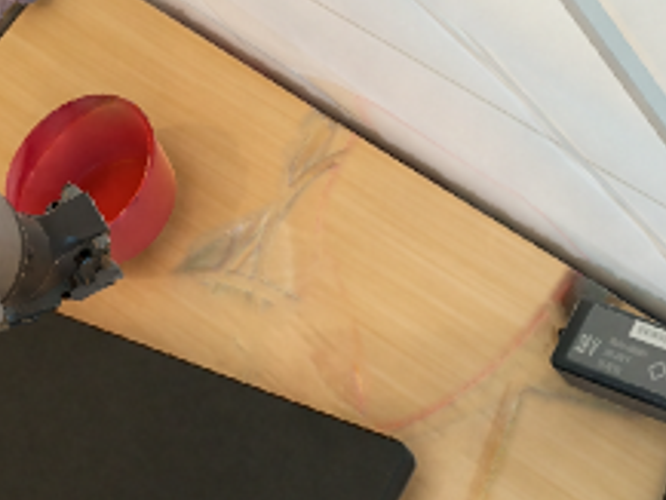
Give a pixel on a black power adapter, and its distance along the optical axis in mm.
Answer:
(612, 363), 1515 mm

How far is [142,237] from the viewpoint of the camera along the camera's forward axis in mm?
1712

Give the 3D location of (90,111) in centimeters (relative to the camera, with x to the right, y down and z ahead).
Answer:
(-14.6, -8.3, 174.5)

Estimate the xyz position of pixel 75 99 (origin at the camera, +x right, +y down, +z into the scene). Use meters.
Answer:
(-0.155, -0.090, 1.741)

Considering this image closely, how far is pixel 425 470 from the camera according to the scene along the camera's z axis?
1570 millimetres

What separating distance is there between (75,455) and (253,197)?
19.1 cm

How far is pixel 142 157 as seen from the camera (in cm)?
176.1

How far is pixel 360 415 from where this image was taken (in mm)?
1606

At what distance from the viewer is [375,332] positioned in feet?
5.341

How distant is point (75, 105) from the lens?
5.714 feet

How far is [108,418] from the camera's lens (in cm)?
165.1

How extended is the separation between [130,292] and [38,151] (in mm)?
106

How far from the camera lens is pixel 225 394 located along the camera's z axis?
5.326 ft
